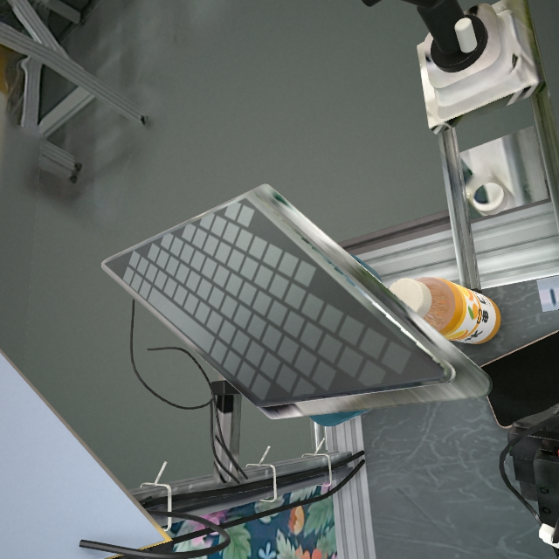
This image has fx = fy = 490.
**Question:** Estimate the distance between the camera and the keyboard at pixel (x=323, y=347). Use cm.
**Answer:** 34.0 cm

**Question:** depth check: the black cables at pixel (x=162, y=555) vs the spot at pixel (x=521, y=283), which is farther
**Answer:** The spot at pixel (x=521, y=283)

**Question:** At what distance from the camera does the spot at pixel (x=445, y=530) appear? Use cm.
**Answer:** 60.9 cm

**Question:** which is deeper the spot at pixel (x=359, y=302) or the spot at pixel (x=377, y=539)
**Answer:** The spot at pixel (x=377, y=539)

